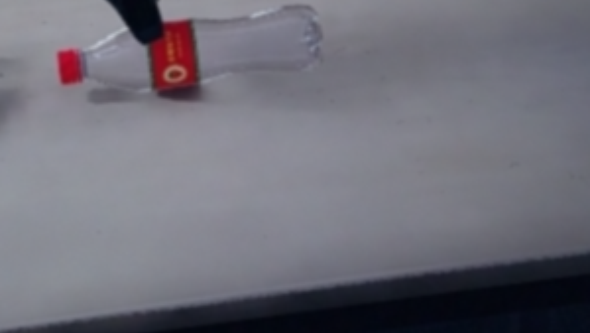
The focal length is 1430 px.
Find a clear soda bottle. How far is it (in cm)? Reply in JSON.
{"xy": [195, 40], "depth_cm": 124.5}
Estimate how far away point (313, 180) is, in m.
1.129
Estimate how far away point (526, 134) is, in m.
1.164
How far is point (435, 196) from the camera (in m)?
1.097
